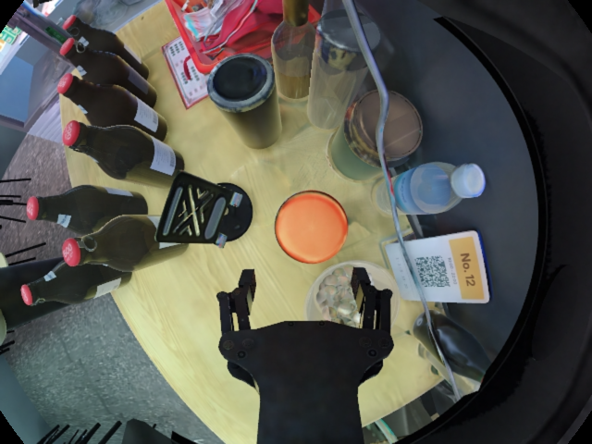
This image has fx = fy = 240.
Is the water bottle at (425, 187) in front of the black phone stand at (215, 219), as seen from the camera?
Answer:
yes
How much distance separates the camera from point (253, 55)? Reply in plain English.
Answer:
The distance from the camera to point (253, 55) is 0.222 m.
Let me know the depth of point (148, 18). Reply in plain English.
Answer:
The camera depth at point (148, 18) is 0.381 m.
Range to the brown beer bottle at (114, 239)? Reply in plain English.
Answer:
The camera is separated from the brown beer bottle at (114, 239) by 0.213 m.
What is the depth value of point (253, 152)? Reply in plain English.
Answer:
The z-distance from the camera to point (253, 152) is 0.389 m.
